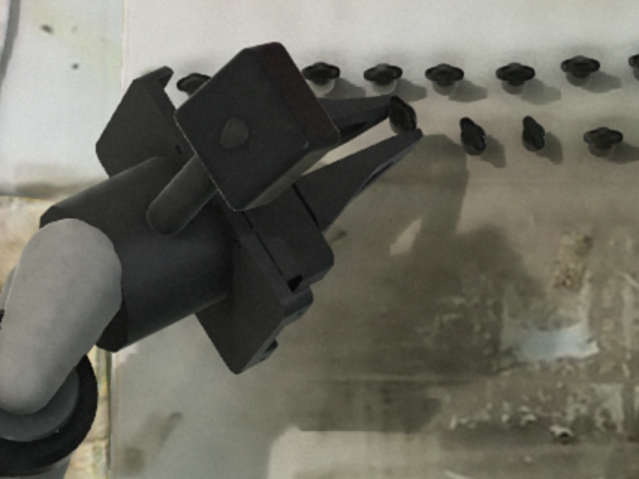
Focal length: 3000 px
From the camera's viewpoint, the closer of the spot at [98, 208] and the spot at [8, 65] is the spot at [98, 208].
The distance of the spot at [626, 17] from the spot at [5, 102] is about 0.280 meters.
The camera sees the spot at [112, 457] at a depth of 1.146 meters.
Looking at the spot at [5, 102] and the spot at [65, 255], the camera sits closer to the spot at [65, 255].
The real-world distance between the spot at [8, 65] and the spot at [355, 434] is approximately 0.252 meters.
A string stretched from the spot at [112, 457] to the spot at [65, 255] would measure 0.143 meters.
